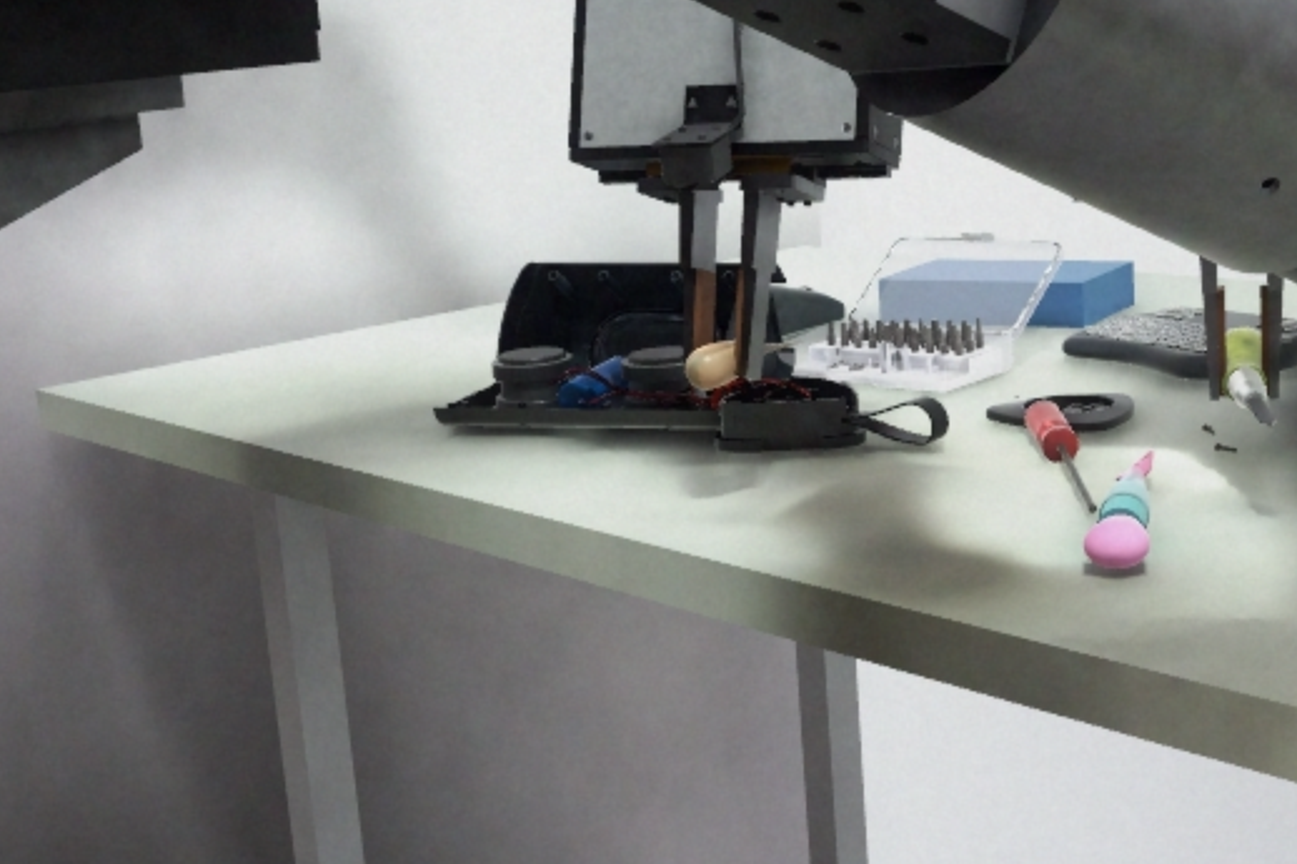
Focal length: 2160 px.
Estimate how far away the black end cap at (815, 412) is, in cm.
108.0
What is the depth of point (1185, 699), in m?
0.698
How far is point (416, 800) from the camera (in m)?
1.625
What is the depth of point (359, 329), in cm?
153.0
